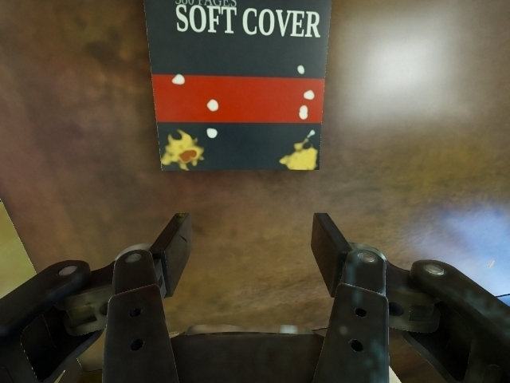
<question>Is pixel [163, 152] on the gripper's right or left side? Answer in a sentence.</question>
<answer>With the gripper as reference, pixel [163, 152] sits to the left.</answer>
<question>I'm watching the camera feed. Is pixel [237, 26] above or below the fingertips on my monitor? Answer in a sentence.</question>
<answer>In the photo, pixel [237, 26] is above the fingertips.</answer>
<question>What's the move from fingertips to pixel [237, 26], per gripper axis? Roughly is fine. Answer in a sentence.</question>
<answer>In the tool frame, pixel [237, 26] is offset from the fingertips by 1 cm to the left, 11 cm up and 4 cm forward.</answer>
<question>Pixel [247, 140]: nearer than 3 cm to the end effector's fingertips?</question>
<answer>no</answer>
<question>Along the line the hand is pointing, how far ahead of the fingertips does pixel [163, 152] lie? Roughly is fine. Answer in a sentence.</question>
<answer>In the gripper's forward direction, the gap from the tips to pixel [163, 152] measures 4 cm.</answer>
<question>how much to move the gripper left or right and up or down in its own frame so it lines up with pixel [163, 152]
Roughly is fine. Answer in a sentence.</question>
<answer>The in-plane displacement from the gripper axis to pixel [163, 152] amounts to 6 cm to the left and 4 cm up.</answer>
